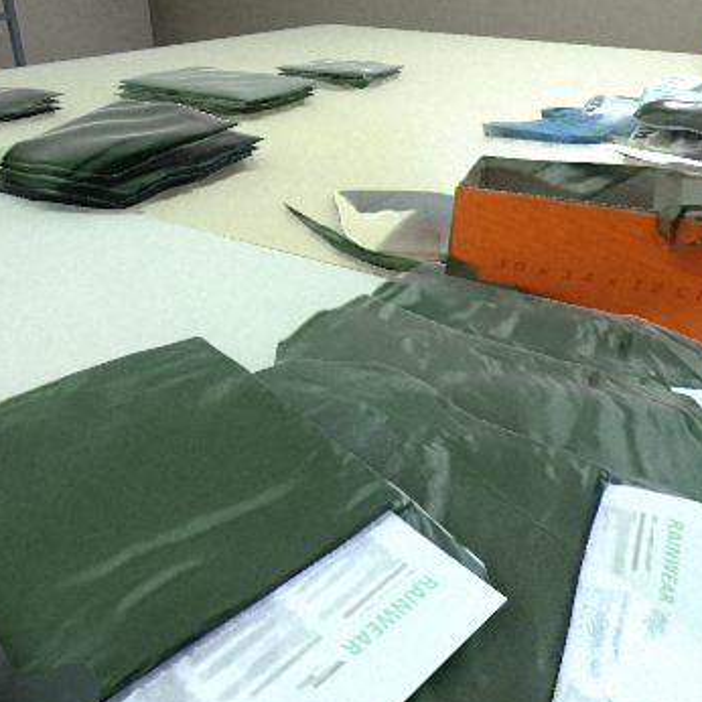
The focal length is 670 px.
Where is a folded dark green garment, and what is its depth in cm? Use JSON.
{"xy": [102, 145], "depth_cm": 91.4}
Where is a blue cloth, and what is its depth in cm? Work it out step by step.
Position in the image: (567, 122)
Opposite edges: (482, 125), (606, 125)
Apparent span = 606 − 482 = 124 px
True span ≈ 24.0 cm
Distance from the camera = focal length × true span ÷ apparent span = 670 × 24.0 ÷ 124 = 129.7 cm
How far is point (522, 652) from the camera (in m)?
0.32
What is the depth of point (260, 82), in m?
1.51
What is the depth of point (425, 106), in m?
1.57
